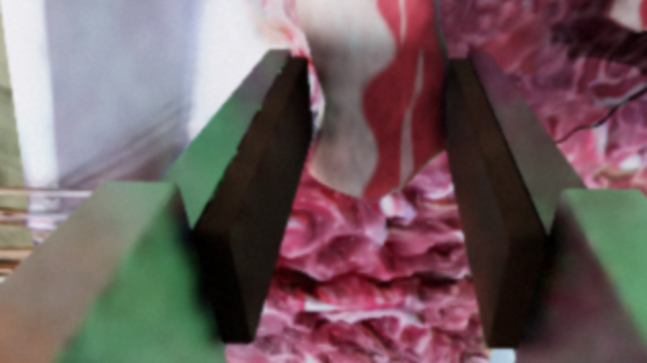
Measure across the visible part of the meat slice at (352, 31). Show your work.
True size ≈ 2.0 cm
Edge pixels: (304, 35), (439, 24)
Apparent size = √((439 − 304)² + (35 − 24)²) = 135 px
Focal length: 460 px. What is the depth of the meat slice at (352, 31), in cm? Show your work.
Distance from the camera = focal length × true size / apparent size = 460 × 2.0 / 135 = 6.8 cm
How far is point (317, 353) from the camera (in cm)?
19.8
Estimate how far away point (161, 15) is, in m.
0.163
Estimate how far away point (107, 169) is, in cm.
17.7
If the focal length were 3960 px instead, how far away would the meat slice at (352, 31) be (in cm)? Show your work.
Distance from the camera = focal length × true size / apparent size = 3960 × 2.0 / 135 = 58.7 cm
